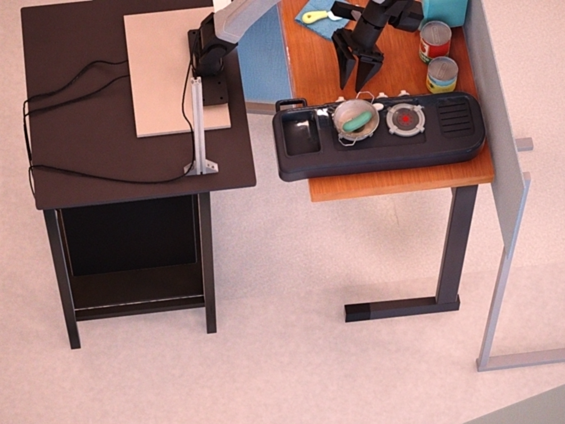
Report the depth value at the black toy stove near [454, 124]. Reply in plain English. The black toy stove near [454, 124] sits about 4.03 m away.
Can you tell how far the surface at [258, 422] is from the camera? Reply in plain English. Looks like 4.51 m.
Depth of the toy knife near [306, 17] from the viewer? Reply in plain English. 4.20 m.
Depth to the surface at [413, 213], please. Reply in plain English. Its depth is about 4.80 m.
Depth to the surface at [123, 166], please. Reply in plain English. 4.03 m or so.
